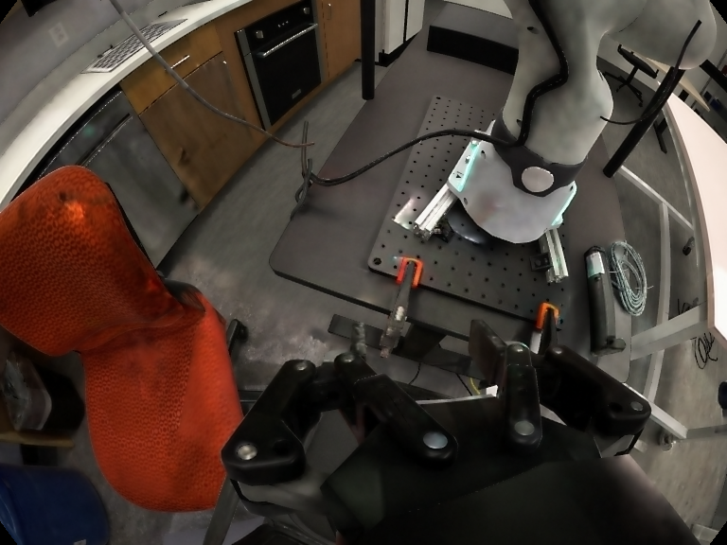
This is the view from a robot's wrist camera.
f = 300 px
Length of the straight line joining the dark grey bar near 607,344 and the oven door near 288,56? 170.1 centimeters
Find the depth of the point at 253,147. 143.6 centimeters
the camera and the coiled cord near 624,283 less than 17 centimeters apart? no
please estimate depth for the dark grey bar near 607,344 32.2 centimeters
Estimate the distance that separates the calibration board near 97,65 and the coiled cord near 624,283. 178.1 centimeters
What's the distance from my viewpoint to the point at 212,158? 121.3 centimeters
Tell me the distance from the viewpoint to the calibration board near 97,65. 68.7 centimeters
